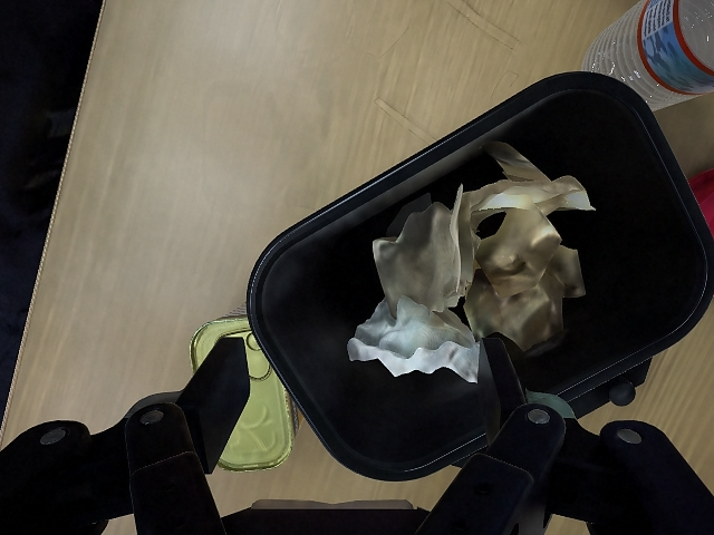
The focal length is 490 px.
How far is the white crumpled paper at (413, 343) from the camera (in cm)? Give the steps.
Actual size ≈ 3.4 cm
Edges: (411, 371), (417, 303)
Size in pixels = sqrt((417 - 411)^2 + (371 - 303)^2) = 68 px
Depth = focal length * actual size / size in pixels = 490 * 3.4 / 68 = 24.5 cm
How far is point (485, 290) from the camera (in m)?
0.248
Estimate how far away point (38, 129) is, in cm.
116.3
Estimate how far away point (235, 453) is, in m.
0.313
